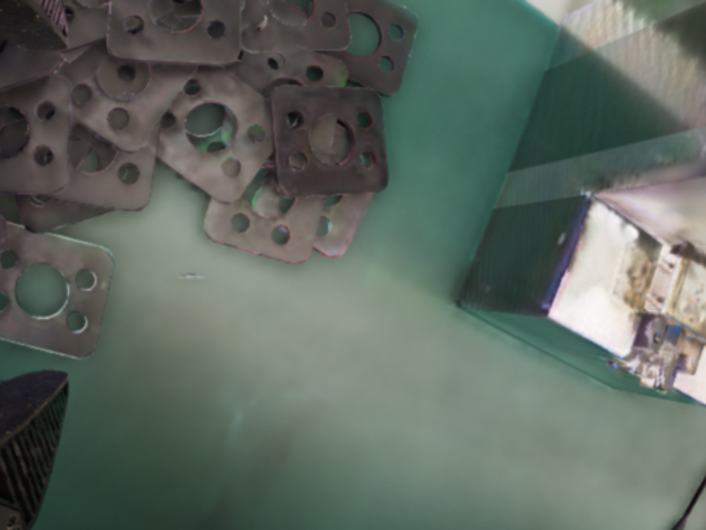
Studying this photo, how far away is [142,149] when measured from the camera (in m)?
0.270

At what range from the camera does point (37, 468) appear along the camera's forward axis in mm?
141

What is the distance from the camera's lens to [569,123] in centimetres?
31.0

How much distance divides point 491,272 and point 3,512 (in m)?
0.248

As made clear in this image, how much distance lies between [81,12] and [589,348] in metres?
0.272

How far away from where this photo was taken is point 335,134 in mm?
310

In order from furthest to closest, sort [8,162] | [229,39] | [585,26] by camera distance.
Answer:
[585,26] → [229,39] → [8,162]

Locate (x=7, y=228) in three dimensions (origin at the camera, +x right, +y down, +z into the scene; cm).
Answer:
(-14.9, -1.3, 25.5)

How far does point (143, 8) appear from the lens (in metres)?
0.255

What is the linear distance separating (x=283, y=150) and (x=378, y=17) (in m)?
0.093

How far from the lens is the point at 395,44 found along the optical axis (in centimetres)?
32.1

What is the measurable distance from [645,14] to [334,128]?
165 mm

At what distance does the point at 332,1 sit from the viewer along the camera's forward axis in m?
0.307

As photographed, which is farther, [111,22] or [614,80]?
[614,80]

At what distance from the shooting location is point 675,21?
25.8 cm

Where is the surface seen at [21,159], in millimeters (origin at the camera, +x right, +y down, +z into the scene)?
(-138, -41, 245)

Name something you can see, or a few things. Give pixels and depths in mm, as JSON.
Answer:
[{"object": "dark grey plate", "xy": [322, 99], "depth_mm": 296}, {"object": "grey face plate", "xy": [41, 248], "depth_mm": 263}, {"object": "grey machine", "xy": [658, 267], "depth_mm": 282}]
